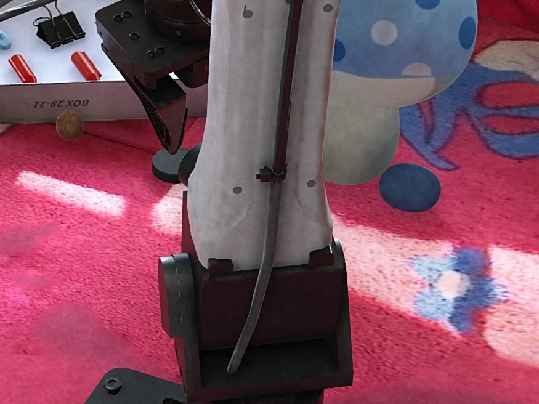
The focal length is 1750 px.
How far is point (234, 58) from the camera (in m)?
0.734
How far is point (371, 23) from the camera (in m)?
1.056
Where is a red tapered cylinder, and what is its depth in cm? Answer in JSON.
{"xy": [86, 70], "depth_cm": 121.8}
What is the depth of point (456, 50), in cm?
107.0
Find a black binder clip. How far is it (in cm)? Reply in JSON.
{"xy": [56, 29], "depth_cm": 125.9}
